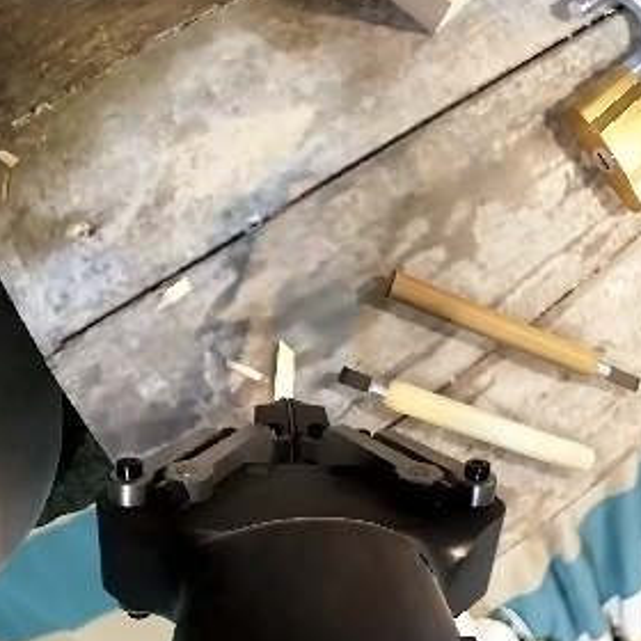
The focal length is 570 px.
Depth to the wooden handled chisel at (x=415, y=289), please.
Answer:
0.231 m from the camera.
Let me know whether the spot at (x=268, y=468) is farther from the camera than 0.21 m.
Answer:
no
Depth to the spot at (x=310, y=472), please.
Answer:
Around 0.141 m.
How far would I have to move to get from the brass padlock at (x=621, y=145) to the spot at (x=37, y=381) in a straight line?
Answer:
0.383 m or so.
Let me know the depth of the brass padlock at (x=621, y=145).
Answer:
Depth: 0.236 m.
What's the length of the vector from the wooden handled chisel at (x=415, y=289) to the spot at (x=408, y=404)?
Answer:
It's about 0.047 m.
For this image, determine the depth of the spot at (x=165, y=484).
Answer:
It's roughly 0.115 m from the lens.
